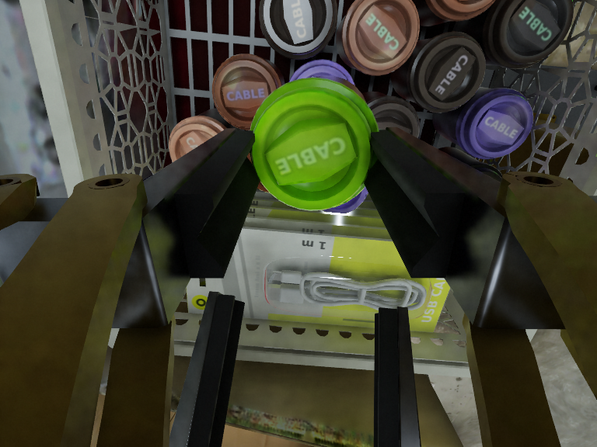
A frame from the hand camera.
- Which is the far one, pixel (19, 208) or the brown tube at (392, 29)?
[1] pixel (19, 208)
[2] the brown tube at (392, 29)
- [2] the brown tube at (392, 29)
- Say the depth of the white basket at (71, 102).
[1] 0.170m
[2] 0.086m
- [1] 0.170m
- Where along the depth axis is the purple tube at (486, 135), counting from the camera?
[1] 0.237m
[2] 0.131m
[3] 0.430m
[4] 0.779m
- [1] 0.237m
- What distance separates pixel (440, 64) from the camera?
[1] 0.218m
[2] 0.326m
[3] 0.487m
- [1] 0.218m
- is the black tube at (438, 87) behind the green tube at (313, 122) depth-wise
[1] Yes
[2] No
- [1] Yes
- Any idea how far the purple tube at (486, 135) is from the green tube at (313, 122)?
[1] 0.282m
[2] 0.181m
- [2] 0.181m
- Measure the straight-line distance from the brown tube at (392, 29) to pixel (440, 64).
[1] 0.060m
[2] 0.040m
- [2] 0.040m
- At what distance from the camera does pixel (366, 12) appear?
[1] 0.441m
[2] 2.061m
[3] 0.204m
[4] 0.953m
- [3] 0.204m
